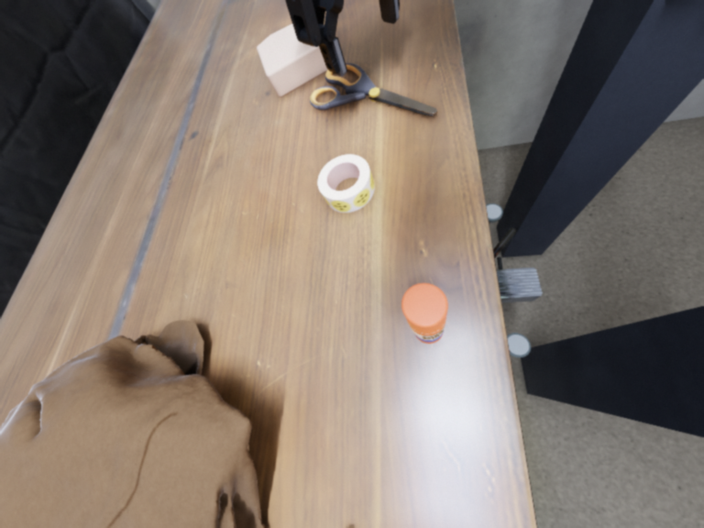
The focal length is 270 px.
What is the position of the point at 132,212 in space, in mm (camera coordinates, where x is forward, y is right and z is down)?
(441, -360, -85)

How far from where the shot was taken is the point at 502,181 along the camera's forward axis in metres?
1.209

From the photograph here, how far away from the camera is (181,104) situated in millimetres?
521

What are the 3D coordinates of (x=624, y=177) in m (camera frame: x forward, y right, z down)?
(1.073, 1.089, -0.346)

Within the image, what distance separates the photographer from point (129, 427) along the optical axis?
195mm

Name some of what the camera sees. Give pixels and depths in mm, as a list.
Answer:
- white tape roll [354,201]: 303 mm

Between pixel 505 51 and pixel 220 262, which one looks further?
pixel 505 51

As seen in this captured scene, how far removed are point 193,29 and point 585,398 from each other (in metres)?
1.188

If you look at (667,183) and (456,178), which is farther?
(667,183)

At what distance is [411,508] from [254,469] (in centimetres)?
12.4

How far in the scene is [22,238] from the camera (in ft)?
1.734

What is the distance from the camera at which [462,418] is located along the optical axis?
0.716 feet

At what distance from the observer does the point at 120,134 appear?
1.791ft

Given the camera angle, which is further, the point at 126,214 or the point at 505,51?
the point at 505,51

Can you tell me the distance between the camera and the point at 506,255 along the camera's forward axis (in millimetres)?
1069

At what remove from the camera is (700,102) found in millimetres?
1015

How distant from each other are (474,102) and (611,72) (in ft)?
2.460

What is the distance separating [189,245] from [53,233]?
0.328m
